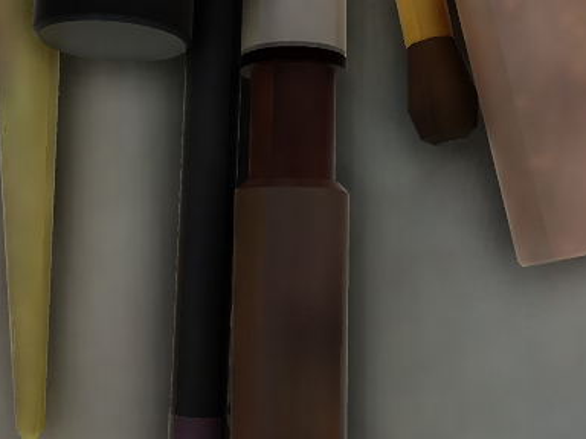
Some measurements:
From the viewpoint of this photo, the small makeup brush near (431, 108) is 10.8 cm away.
From the viewpoint of this photo, the surface at (344, 212) is 10.6 cm away.
From the viewpoint of this photo, the brown lip gloss tube near (272, 258) is 10.2 cm away.
From the viewpoint of this photo, the pink cylinder near (542, 48) is 10.0 cm away.
